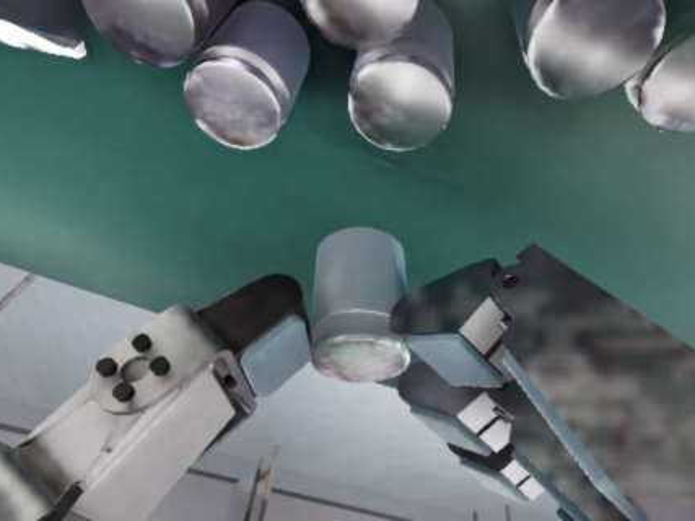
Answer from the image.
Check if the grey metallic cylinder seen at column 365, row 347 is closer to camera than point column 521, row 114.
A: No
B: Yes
B
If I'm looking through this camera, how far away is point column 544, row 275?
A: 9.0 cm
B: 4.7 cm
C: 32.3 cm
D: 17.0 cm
A
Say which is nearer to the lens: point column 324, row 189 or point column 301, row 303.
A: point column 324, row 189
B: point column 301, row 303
B
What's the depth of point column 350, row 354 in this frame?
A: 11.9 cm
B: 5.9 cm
A
